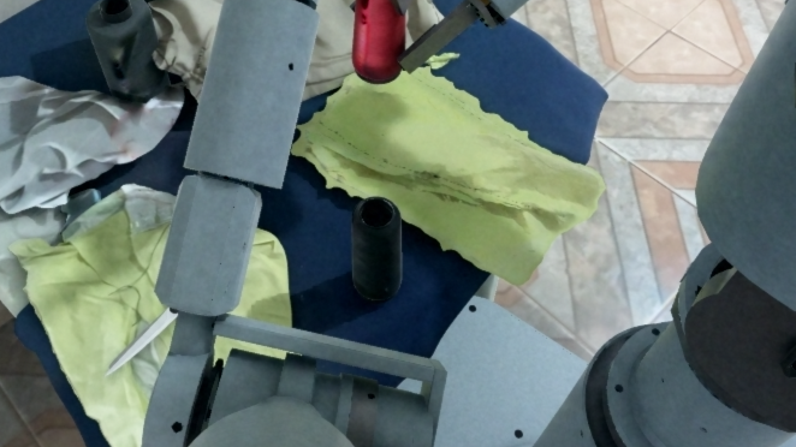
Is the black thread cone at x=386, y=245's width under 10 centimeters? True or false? True
